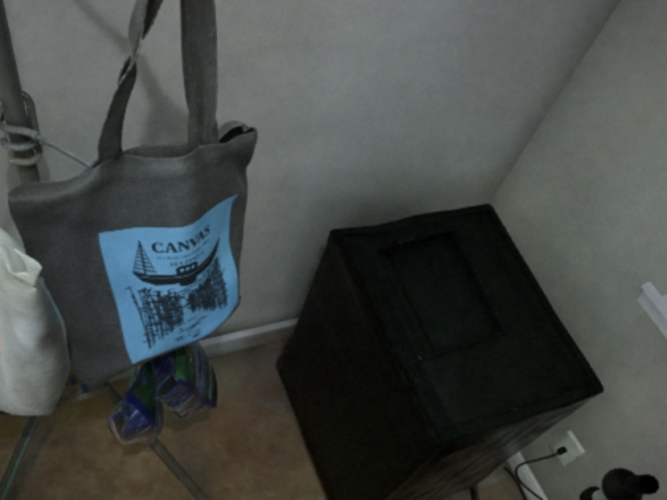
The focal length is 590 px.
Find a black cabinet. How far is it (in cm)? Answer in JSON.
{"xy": [467, 372], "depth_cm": 131.5}
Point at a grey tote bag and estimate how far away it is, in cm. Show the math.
Pixel: (164, 229)
Edge pixels: (16, 225), (254, 148)
Size in the image = √((254 − 16)² + (225 − 148)²) = 250 px
True size ≈ 28.6 cm
Depth = focal length × true size / size in the image = 590 × 28.6 / 250 = 67.5 cm
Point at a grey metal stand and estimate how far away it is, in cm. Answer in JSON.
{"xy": [25, 138], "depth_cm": 85.1}
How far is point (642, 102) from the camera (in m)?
1.34
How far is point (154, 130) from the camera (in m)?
1.13
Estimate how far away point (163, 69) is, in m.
1.03
